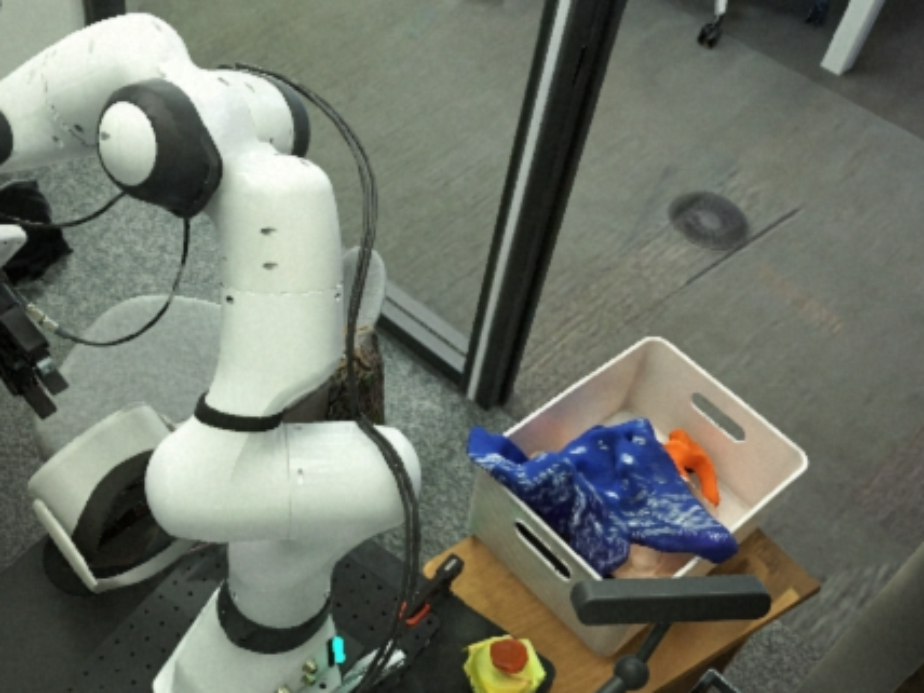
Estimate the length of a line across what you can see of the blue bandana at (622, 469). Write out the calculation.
Real size ≈ 18.8 cm
Edge pixels: (564, 535), (655, 434)
Apparent size = √((655 - 564)² + (535 - 434)²) = 136 px
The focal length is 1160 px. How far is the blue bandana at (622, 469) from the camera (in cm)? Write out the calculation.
Distance = focal length × real size / apparent size = 1160 × 18.8 / 136 = 160.4 cm
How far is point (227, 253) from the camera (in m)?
1.004
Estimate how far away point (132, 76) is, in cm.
103.5
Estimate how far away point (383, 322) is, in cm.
273.6
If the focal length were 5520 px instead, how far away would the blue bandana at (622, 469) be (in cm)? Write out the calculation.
Distance = focal length × real size / apparent size = 5520 × 18.8 / 136 = 763.1 cm
